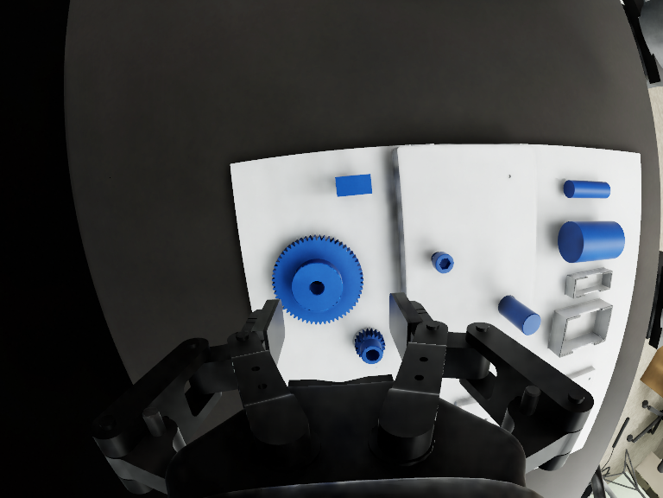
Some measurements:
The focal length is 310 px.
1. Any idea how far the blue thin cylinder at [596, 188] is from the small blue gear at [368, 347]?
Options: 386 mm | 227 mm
227 mm
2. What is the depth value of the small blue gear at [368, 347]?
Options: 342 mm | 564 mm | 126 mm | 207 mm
207 mm
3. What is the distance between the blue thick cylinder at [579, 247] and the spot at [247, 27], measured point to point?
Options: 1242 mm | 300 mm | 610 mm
300 mm
